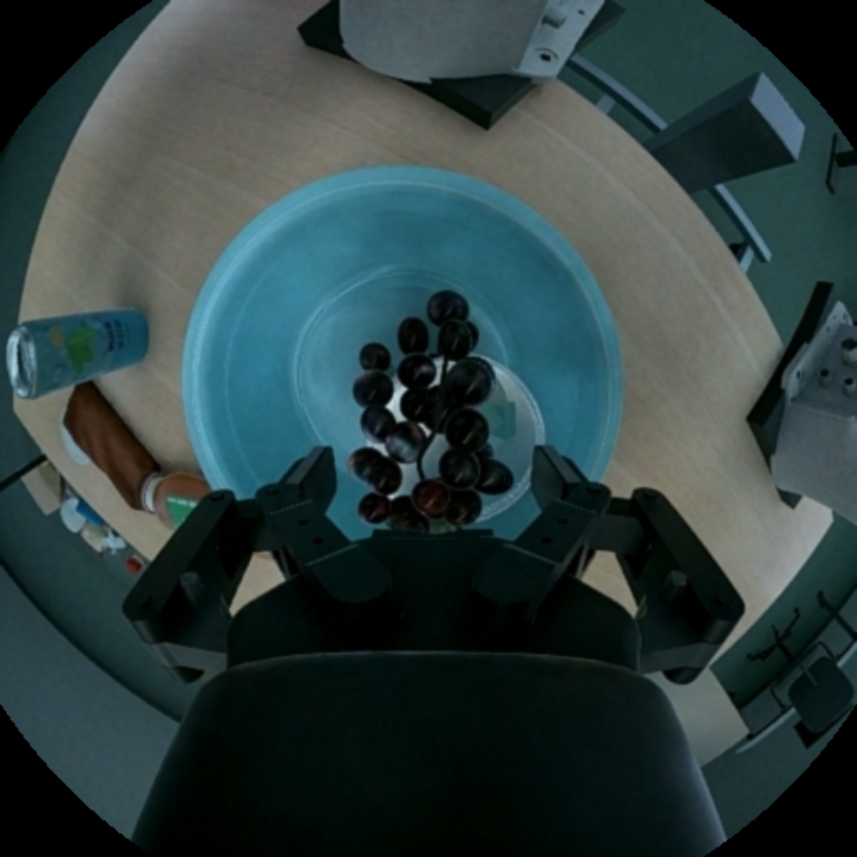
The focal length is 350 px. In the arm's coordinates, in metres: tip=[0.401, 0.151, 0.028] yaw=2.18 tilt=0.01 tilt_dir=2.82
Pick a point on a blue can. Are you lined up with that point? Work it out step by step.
Blue can: pixel (97, 348)
Going straight down, the gripper lands at: (433, 440)
Gap right in the image ≈ -0.233 m
Gap up in the image ≈ 0.066 m
Image right, in the arm's axes = (cos(yaw), sin(yaw)) = (cos(2.18), sin(2.18)) = (-0.572, 0.820)
Image up, in the arm's axes = (-sin(yaw), cos(yaw)) = (-0.820, -0.572)
Move = gap right × image right + gap up × image up = -0.233 × (-0.572, 0.820) + 0.066 × (-0.820, -0.572) = (0.079, -0.229) m
New position = tip + move = (0.401, 0.151) + (0.079, -0.229) = (0.480, -0.078) m
Length of the move = √(0.079² + (-0.229)²) = 0.242 m
Lined up (within 0.02 m)? 0.242 ≥ 0.02, so no
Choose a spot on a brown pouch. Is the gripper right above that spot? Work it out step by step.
Brown pouch: pixel (79, 420)
Going straight down, the gripper lands at: (433, 440)
Gap right in the image ≈ -0.361 m
Gap up in the image ≈ 0.000 m
Image right, in the arm's axes = (cos(yaw), sin(yaw)) = (cos(2.18), sin(2.18)) = (-0.572, 0.820)
Image up, in the arm's axes = (-sin(yaw), cos(yaw)) = (-0.820, -0.572)
Move = gap right × image right + gap up × image up = -0.361 × (-0.572, 0.820) + 0.000 × (-0.820, -0.572) = (0.206, -0.296) m
New position = tip + move = (0.401, 0.151) + (0.206, -0.296) = (0.607, -0.145) m
Length of the move = √(0.206² + (-0.296)²) = 0.361 m
Lined up (within 0.02 m)? 0.361 ≥ 0.02, so no
